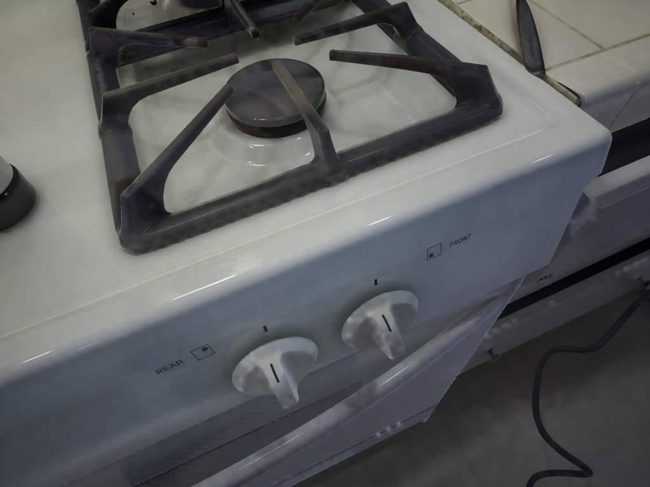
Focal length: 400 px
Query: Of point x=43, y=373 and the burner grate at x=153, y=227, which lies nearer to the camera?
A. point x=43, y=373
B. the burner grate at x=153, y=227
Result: A
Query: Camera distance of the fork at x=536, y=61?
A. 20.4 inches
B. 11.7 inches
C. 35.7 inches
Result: B
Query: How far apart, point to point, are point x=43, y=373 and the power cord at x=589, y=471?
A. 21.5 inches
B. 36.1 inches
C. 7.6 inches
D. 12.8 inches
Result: A
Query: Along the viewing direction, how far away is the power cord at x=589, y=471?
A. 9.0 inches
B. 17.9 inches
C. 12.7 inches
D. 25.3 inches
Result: B
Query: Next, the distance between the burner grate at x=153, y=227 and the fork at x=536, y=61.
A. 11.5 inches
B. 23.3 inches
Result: A
